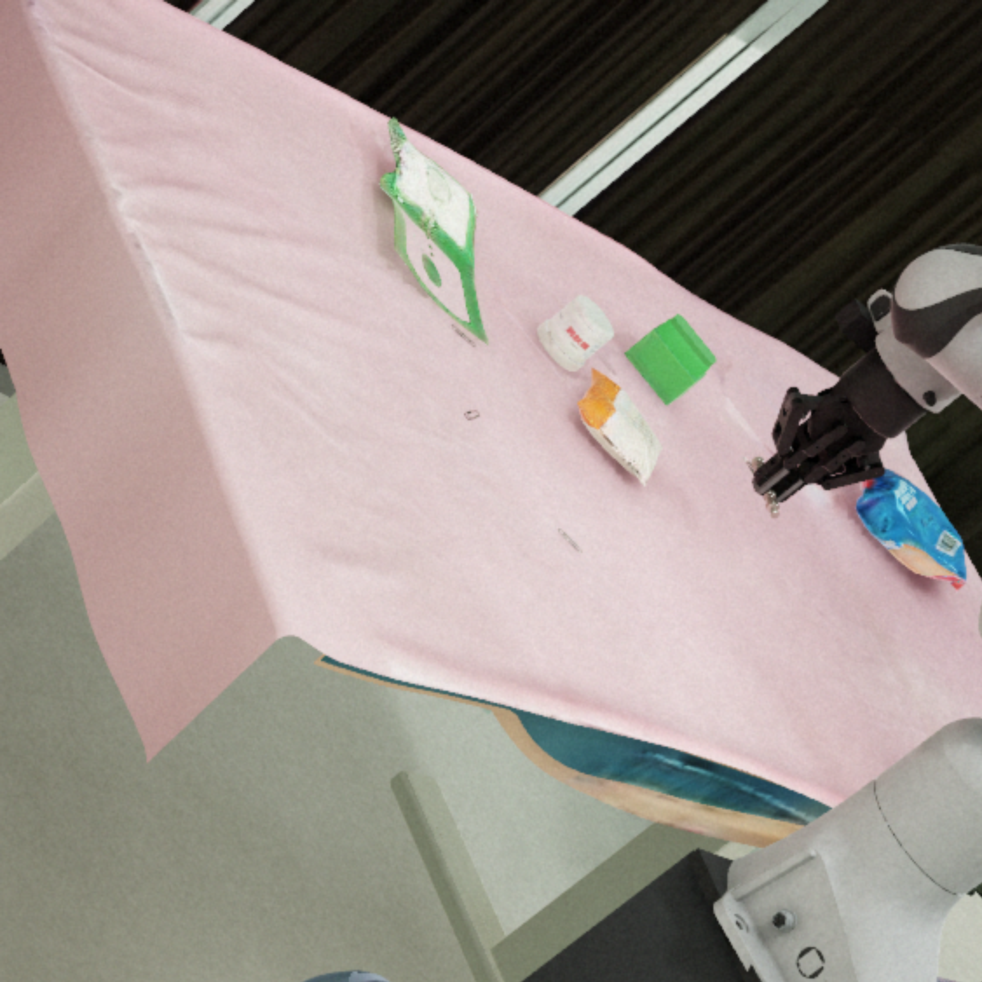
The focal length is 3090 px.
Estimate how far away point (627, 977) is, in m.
2.367
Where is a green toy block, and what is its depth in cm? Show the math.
Location: (679, 351)
Edge pixels: (650, 331), (694, 385)
Size in the image = √((694 - 650)² + (385 - 331)²) = 70 px
Real size ≈ 6.7 cm
Depth = focal length × real size / size in the image = 3090 × 6.7 / 70 = 295.8 cm
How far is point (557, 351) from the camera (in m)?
2.809
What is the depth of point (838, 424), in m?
2.768
